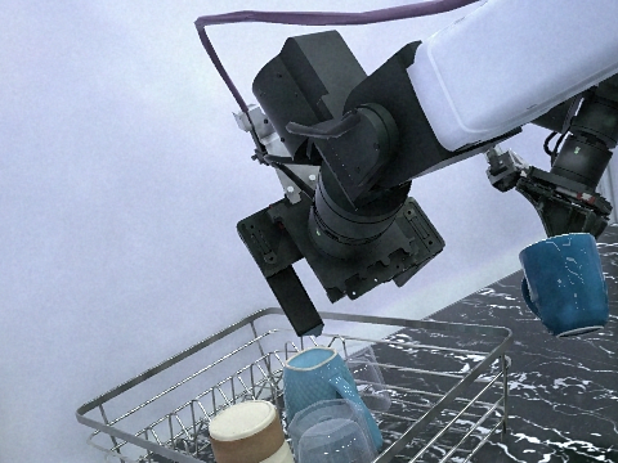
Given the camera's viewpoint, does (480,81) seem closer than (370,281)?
Yes

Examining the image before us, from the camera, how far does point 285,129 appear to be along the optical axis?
16.25 inches

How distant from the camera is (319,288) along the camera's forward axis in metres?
1.01

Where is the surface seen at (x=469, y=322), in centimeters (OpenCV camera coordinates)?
(25.2, 14.2, 99.3)

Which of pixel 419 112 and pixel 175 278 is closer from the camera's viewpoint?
pixel 419 112

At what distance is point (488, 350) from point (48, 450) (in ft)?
1.94

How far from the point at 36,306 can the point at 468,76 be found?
678 millimetres

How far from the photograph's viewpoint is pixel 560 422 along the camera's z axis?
0.67 metres

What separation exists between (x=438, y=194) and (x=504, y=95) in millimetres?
858

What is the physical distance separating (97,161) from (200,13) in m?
0.25

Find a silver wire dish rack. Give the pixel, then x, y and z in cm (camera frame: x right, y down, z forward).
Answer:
(419,426), at (9.1, 16.1, 52.4)

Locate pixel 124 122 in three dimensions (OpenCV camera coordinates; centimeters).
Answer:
(-24.0, -14.2, 84.6)

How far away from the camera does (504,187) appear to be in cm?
83.4

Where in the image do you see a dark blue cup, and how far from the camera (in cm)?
(559,283), 66.6 cm

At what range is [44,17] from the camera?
31.20 inches

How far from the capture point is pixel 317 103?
38.4 cm

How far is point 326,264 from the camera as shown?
48.0 cm

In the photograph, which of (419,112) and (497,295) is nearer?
(419,112)

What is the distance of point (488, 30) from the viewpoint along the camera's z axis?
274 mm
